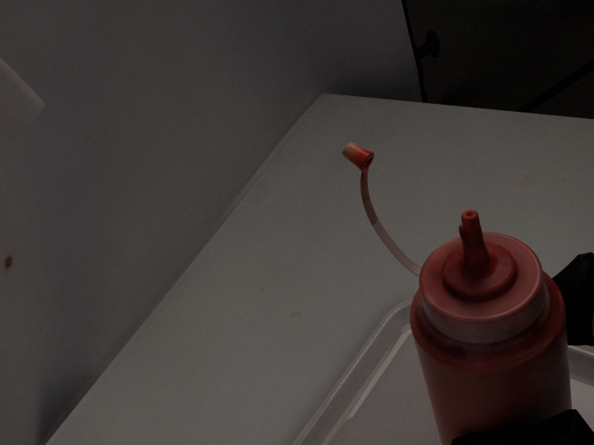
Now determine: the point at <548, 217> or the point at <303, 186>, which is farther from the camera?
the point at <303, 186>
I'm wondering how far the point at <548, 217> is from the point at <303, 186>.
221 mm
depth from camera for the point at <584, 188>
634 mm
